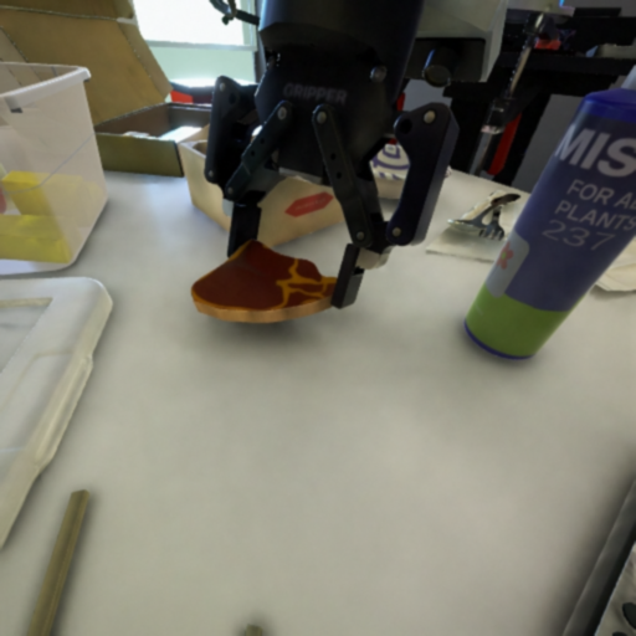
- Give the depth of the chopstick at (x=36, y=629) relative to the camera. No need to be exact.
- 10 centimetres.
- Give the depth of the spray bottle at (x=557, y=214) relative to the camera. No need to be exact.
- 14 centimetres.
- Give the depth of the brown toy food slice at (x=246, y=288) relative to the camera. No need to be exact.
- 18 centimetres.
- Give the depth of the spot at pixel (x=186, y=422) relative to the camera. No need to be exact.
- 16 centimetres.
